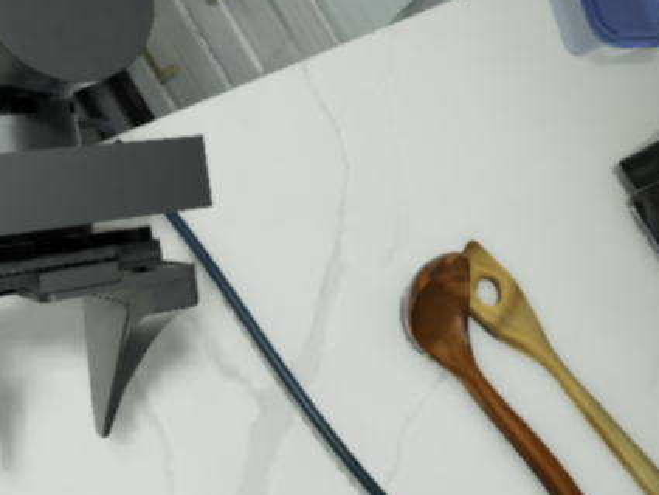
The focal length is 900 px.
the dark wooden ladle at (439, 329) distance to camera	728 millimetres.
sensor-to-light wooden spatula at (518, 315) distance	767 millimetres.
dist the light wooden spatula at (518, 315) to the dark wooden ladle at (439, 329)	83 millimetres.
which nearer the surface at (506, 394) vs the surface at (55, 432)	The surface at (55, 432).
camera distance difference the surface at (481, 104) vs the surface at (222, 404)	187 millimetres.
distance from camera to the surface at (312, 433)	663 millimetres.
